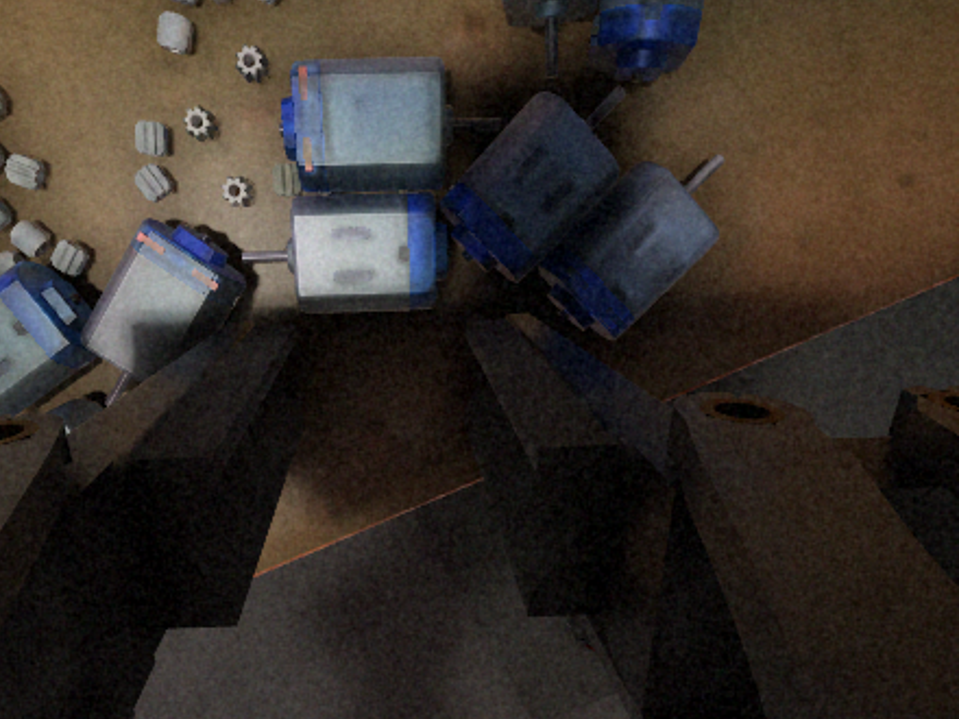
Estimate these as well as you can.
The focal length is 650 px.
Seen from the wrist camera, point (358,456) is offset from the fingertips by five millimetres to the left.
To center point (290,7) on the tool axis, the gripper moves fifteen millimetres to the left and sixty millimetres up.
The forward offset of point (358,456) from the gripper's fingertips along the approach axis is six millimetres.
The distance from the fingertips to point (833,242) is eighty-nine millimetres.
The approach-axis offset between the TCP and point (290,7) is thirteen millimetres.
